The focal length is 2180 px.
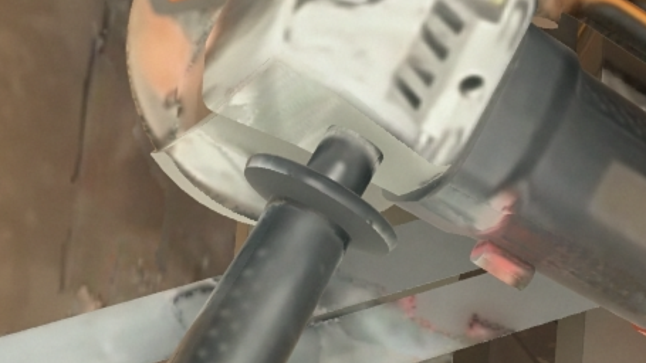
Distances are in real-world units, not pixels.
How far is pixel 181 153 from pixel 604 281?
14.2 cm

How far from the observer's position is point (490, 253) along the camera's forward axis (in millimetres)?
698

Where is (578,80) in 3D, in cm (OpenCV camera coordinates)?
(7.9, -3.2, 68.4)

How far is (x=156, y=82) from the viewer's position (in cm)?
72.3

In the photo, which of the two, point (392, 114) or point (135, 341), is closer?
point (392, 114)

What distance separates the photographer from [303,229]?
0.666 metres

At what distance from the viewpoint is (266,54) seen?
2.225 feet

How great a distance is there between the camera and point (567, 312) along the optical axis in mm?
759

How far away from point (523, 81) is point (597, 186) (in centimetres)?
4.2

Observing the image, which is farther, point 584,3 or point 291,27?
point 584,3

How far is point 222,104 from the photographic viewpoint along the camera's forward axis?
0.700 metres

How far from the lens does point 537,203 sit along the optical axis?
26.85 inches

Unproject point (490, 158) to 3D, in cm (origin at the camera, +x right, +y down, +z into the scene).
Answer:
(5.1, -0.7, 67.0)

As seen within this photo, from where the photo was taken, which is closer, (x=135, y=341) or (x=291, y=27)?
(x=291, y=27)

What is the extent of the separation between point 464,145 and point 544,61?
0.123 feet

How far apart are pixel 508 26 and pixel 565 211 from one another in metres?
0.061

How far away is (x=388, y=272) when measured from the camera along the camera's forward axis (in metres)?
0.751

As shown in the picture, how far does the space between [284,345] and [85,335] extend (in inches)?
3.84

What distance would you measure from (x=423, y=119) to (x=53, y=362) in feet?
0.517

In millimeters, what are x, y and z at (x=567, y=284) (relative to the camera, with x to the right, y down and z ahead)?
(79, 33, 713)

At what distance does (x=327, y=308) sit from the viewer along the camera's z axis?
0.746 meters
